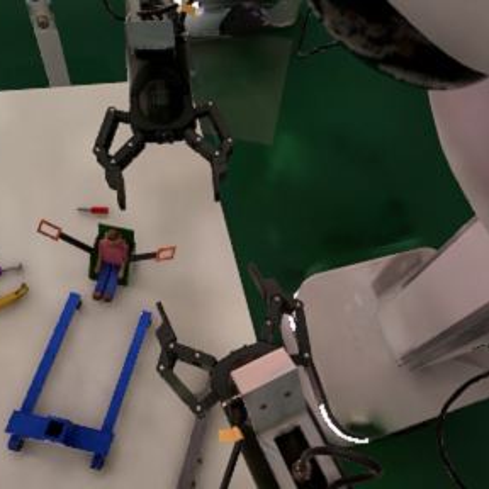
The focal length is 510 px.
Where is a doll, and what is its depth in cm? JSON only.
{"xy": [114, 253], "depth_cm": 89.0}
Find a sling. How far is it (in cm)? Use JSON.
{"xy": [134, 258], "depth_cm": 87.8}
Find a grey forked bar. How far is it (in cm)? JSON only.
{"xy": [199, 425], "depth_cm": 81.1}
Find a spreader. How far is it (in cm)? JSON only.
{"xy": [17, 265], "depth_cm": 88.3}
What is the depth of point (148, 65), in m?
0.559
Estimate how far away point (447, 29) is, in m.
0.270
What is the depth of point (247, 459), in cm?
42.8
